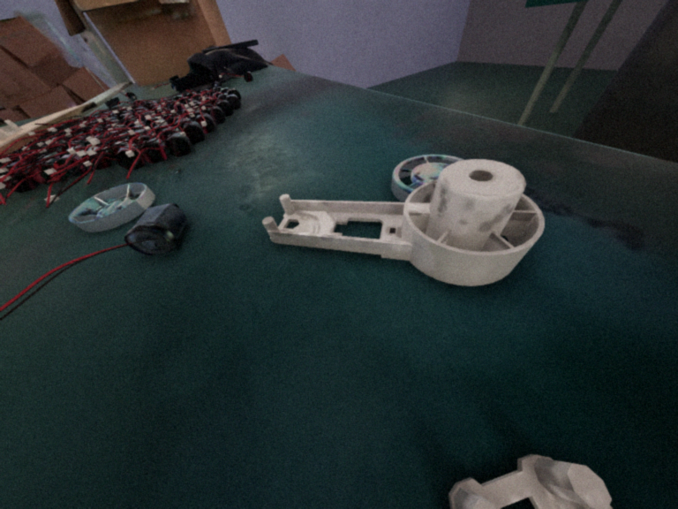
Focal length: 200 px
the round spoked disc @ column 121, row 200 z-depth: 12.7 centimetres
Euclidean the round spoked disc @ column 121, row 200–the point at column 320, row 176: 12.8 centimetres
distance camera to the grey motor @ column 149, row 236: 8.5 centimetres
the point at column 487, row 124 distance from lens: 14.0 centimetres
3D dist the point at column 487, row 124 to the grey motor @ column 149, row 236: 21.0 centimetres
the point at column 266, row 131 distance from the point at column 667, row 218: 24.3 centimetres
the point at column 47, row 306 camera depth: 8.0 centimetres
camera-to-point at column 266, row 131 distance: 18.9 centimetres
